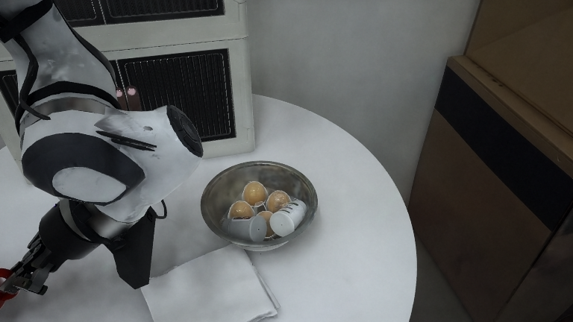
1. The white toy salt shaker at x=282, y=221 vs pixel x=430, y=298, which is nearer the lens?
the white toy salt shaker at x=282, y=221
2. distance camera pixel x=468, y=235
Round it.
approximately 4 feet
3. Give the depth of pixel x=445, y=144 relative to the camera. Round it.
approximately 4 feet
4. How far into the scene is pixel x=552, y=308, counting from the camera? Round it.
approximately 4 feet
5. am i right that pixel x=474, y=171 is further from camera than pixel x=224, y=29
yes
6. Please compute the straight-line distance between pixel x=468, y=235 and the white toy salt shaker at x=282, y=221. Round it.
approximately 3 feet
